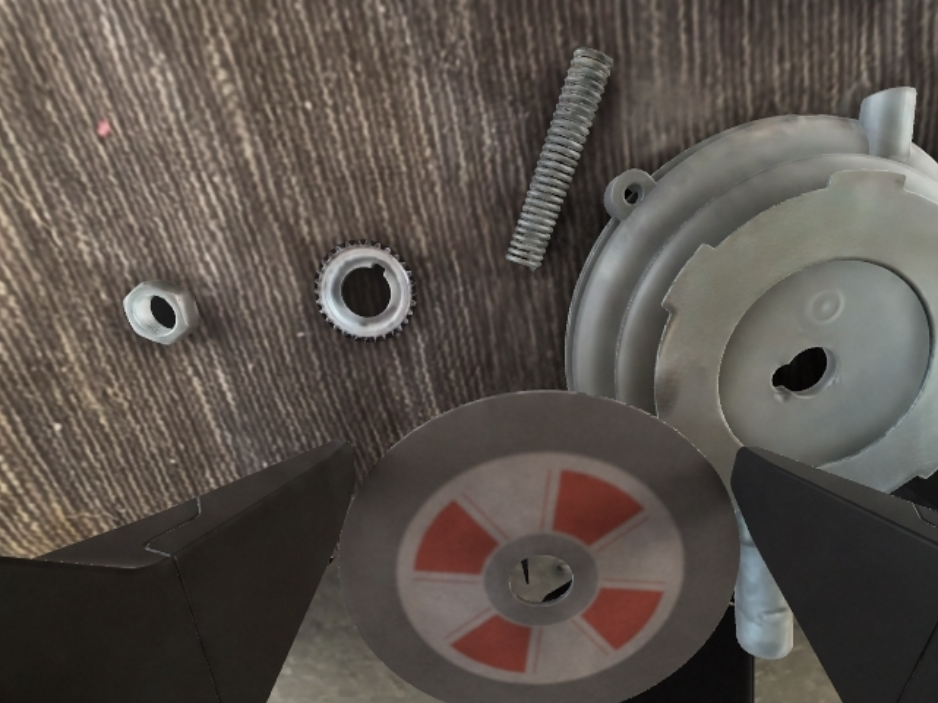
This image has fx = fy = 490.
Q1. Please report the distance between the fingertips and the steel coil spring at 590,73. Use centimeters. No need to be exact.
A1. 12 centimeters

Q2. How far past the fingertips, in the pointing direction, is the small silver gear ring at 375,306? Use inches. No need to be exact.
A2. 3 inches

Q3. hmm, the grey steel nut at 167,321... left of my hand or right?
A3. left

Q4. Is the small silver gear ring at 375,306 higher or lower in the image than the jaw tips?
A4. higher

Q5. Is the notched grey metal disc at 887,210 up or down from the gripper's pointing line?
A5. up

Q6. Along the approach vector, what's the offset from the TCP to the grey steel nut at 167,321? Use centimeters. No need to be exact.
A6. 8 centimeters

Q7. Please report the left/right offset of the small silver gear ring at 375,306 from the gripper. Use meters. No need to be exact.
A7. left: 0.05 meters

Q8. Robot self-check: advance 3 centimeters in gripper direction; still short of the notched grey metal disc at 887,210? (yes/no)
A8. yes

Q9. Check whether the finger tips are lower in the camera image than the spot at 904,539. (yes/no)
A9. no

